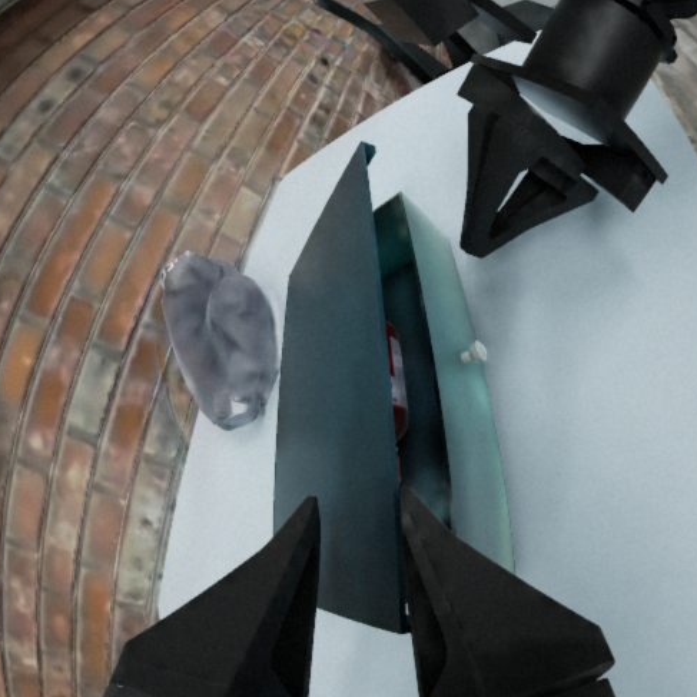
Taking the grey baseball cap at (238, 319) as the closer one, how much farther is the chair at (397, 47) (centimetres)? Round it. Tell me briefly.
Roughly 29 cm farther from the camera.
What distance is the surface at (414, 457) from the camera at (centimetres)? Round it. Tell me briefly.
22 cm from the camera.
Determine the additional camera distance of the surface at (368, 295) over the surface at (395, 577). I need it in centimetres. Round it. Tell me briefly.
The gap is 6 cm.
Under 20 cm from the camera, the surface at (312, 573)?
yes
Depth reading at the surface at (331, 266) (centimetres)? Round it. Tell me briefly.
Looks like 20 cm.
